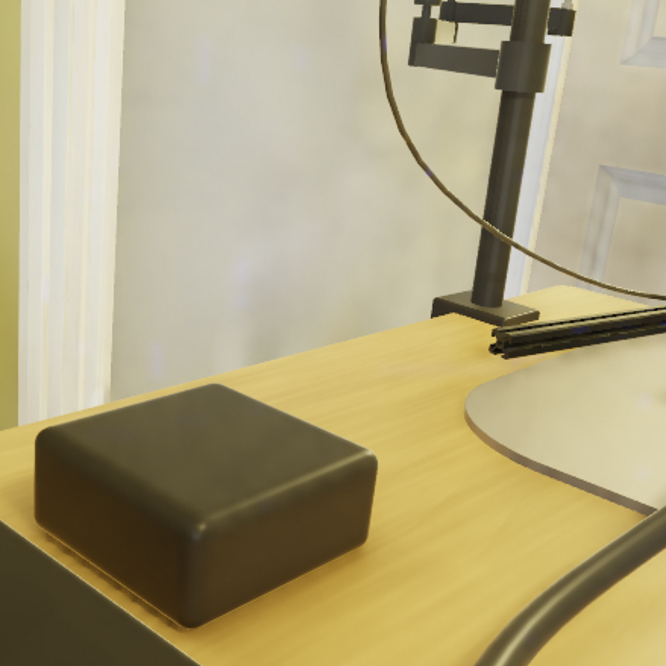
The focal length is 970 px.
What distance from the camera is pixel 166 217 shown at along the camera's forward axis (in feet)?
4.214

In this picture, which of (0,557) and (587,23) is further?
(587,23)

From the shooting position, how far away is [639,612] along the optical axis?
447 mm

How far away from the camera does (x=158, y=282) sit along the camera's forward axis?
1.305m

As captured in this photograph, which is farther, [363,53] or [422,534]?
[363,53]

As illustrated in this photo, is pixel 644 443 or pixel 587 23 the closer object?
pixel 644 443

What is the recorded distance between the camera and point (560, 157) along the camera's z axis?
6.019ft

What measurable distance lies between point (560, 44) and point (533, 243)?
1.187 feet

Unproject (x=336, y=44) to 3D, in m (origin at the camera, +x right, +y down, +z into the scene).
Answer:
(0.003, -0.426, 1.450)

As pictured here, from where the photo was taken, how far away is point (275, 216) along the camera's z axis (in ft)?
4.755

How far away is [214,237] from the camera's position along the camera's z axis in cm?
136.4

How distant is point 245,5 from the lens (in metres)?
1.292

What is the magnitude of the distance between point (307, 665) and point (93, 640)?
16.5 cm

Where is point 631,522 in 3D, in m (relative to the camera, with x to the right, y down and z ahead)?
(0.157, 0.101, 0.532)

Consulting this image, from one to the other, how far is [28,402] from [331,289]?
553 mm

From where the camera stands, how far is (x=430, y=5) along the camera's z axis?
41.02 inches

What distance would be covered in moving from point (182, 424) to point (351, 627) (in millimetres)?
122
